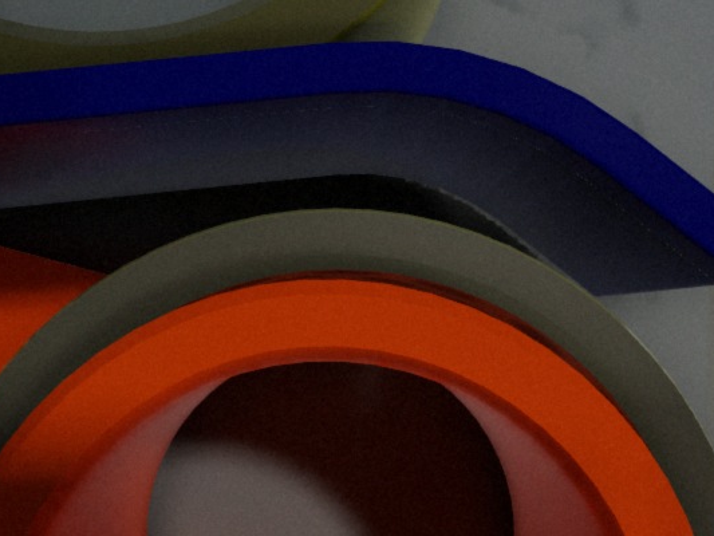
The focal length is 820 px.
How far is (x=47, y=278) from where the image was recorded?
12.9cm

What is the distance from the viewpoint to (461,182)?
123 mm

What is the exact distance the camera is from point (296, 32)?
92mm

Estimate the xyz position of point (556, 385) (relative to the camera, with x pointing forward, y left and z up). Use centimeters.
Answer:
(7.8, -1.9, -1.1)

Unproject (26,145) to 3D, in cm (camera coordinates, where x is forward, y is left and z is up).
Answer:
(9.4, 3.8, 1.4)

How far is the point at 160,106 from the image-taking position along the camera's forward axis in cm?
7.8

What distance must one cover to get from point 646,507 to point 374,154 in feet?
0.200

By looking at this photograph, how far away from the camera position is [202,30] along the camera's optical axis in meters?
0.091

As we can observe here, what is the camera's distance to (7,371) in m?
0.084

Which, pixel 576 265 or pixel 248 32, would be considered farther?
pixel 576 265

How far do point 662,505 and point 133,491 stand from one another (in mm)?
72

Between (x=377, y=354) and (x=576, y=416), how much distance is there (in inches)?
0.77

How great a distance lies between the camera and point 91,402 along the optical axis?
0.252ft

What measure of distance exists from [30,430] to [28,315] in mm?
56

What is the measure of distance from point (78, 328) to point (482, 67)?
0.158ft

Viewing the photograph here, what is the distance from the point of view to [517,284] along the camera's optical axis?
3.47 inches

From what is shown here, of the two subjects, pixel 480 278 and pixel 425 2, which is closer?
pixel 480 278

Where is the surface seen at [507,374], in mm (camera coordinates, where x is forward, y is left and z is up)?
(78, -14, -10)

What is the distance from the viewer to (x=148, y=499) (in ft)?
0.426

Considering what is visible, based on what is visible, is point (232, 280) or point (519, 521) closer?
point (232, 280)

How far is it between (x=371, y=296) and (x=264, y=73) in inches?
0.93
